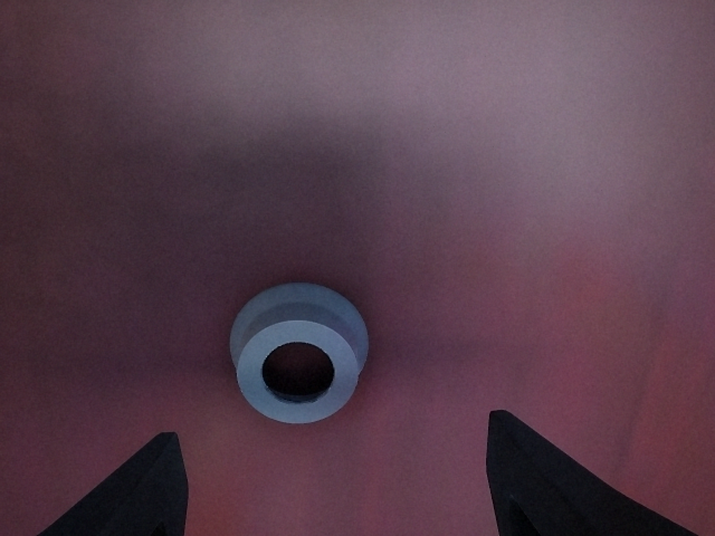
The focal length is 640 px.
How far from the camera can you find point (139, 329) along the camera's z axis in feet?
0.57

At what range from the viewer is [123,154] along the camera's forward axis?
0.15m

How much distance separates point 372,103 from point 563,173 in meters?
0.05

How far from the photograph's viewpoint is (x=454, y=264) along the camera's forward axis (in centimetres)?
17.0

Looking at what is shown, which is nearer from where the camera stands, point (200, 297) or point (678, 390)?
point (200, 297)

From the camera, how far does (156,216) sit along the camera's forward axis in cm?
16.1

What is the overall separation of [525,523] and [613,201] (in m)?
0.10

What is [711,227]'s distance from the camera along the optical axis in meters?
0.17

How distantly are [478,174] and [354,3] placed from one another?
0.05m

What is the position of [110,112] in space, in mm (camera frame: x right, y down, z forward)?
(-58, -37, 150)

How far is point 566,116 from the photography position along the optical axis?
15.7 cm

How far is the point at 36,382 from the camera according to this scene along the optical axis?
0.18 metres

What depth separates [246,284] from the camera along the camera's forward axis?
16.9cm

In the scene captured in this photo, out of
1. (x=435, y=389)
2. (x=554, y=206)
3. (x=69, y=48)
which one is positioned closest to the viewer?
(x=69, y=48)

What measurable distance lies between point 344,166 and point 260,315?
0.04 metres

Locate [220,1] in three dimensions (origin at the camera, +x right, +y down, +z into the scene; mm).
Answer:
(-30, -59, 142)

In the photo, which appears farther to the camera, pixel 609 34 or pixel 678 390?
pixel 678 390
